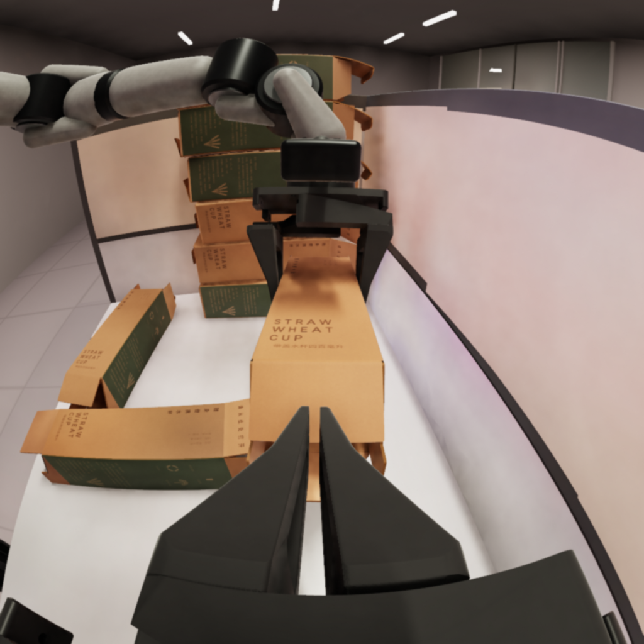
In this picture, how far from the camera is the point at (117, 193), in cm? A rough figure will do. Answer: 45 centimeters
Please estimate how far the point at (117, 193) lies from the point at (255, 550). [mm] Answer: 588 millimeters
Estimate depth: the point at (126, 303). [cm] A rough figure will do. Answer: 45 centimeters
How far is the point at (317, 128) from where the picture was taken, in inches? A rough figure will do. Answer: 9 inches
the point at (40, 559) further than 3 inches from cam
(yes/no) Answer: yes
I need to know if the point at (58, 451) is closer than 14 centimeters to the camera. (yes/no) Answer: no
